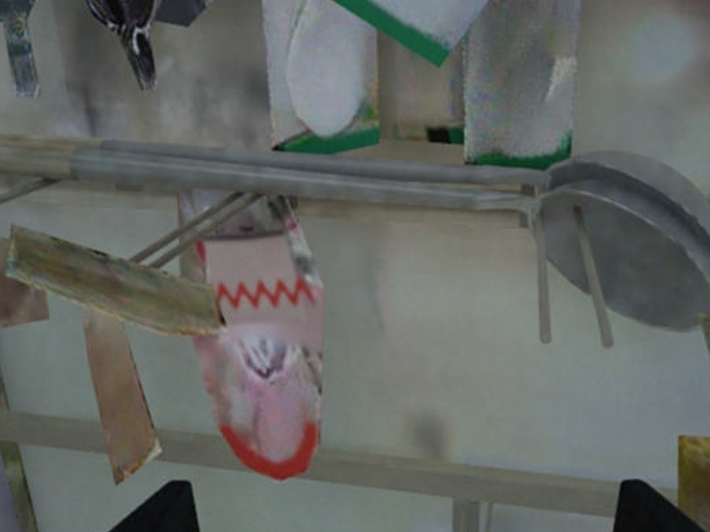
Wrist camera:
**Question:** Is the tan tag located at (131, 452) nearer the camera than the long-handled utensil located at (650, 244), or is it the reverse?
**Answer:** the long-handled utensil

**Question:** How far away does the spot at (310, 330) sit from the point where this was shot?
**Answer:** 20.7in

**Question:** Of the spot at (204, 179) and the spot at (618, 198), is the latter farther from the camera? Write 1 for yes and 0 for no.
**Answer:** 0

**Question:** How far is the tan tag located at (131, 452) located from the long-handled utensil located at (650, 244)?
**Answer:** 16.3in

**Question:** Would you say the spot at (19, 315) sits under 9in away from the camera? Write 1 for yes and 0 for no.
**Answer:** 0

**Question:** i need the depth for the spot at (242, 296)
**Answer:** 20.9in

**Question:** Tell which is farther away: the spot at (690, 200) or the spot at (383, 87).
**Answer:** the spot at (383, 87)

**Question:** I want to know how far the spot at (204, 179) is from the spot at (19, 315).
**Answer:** 6.7in

